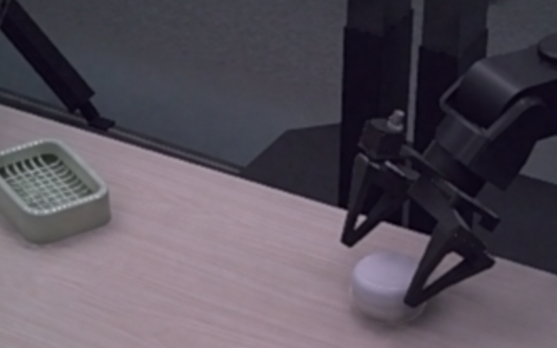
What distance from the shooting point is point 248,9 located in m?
3.351

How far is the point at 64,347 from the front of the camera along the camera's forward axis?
1464 mm

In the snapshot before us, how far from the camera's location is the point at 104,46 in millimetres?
3223

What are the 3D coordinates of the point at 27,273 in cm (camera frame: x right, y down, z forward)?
(-22.2, 8.8, 155.3)

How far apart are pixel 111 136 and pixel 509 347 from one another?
5.034 ft

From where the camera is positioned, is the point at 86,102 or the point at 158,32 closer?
the point at 86,102

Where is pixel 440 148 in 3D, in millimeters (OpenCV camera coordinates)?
(135, -22, 1465)

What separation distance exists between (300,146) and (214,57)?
0.772 metres

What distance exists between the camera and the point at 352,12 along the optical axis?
1987mm

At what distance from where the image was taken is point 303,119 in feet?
9.855

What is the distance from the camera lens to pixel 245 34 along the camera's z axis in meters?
3.265

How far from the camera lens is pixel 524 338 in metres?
1.478

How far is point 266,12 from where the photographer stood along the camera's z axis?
131.51 inches

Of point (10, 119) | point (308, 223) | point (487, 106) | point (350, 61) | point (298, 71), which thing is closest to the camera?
point (487, 106)

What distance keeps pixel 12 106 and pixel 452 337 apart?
5.413 ft

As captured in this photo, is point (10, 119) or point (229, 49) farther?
point (229, 49)

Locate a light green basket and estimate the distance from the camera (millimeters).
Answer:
[2, 198], 1617 millimeters

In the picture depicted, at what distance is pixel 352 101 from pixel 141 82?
3.664 ft
